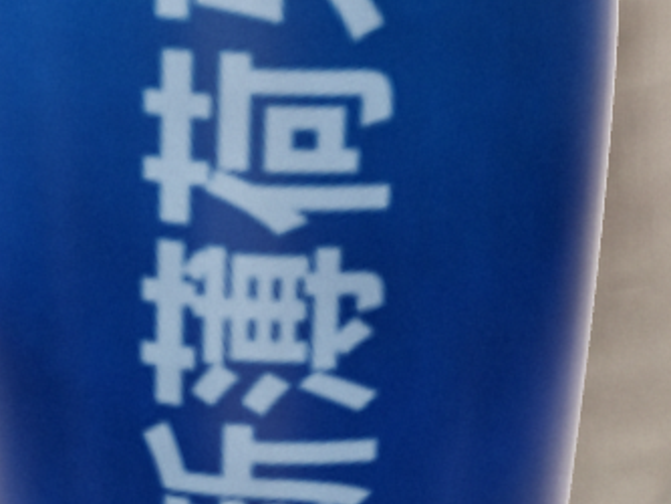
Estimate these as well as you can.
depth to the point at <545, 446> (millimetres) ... 97
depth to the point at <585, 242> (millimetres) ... 95
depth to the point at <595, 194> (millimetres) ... 95
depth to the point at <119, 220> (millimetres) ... 86
